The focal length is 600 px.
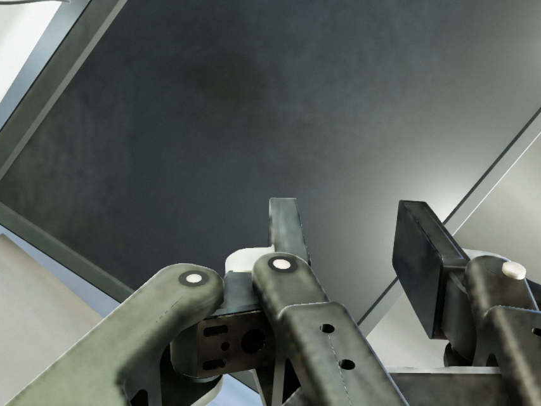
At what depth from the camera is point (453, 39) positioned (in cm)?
46.9

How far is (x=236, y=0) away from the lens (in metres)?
0.445

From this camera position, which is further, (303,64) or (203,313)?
(303,64)

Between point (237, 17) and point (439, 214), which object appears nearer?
point (237, 17)

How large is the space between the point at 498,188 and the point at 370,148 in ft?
0.738

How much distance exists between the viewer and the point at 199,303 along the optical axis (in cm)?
11.2

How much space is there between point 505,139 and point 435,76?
0.080 metres

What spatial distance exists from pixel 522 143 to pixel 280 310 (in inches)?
17.35

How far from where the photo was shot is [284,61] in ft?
1.508

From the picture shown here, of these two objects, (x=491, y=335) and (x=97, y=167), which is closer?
(x=491, y=335)

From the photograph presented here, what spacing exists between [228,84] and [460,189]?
8.19 inches

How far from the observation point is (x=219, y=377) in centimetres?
12.6

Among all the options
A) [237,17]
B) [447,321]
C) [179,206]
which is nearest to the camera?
[447,321]

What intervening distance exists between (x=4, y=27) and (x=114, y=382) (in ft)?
2.105

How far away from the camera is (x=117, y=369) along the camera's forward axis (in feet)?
0.302

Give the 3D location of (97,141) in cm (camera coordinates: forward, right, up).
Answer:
(46.0, -13.3, 4.8)

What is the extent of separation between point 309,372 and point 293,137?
394 mm

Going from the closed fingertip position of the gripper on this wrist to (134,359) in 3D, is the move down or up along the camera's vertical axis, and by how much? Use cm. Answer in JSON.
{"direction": "down", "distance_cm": 1.7}

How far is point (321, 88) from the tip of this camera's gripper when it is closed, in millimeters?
310

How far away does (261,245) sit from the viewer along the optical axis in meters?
0.493

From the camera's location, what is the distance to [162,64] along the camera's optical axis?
1.479 feet

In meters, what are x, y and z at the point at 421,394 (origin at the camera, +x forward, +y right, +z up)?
(0.094, 0.023, -0.030)

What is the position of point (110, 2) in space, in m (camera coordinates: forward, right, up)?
(0.435, -0.116, 0.146)

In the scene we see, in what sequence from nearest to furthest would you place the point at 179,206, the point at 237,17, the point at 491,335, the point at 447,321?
the point at 491,335 → the point at 447,321 → the point at 237,17 → the point at 179,206

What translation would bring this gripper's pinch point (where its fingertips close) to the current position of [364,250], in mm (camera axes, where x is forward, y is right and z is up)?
(331, 57, -32)

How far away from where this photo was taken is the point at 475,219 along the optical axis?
0.676m

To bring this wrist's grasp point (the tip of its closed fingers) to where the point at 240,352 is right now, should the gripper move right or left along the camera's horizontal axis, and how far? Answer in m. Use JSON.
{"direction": "left", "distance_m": 0.027}
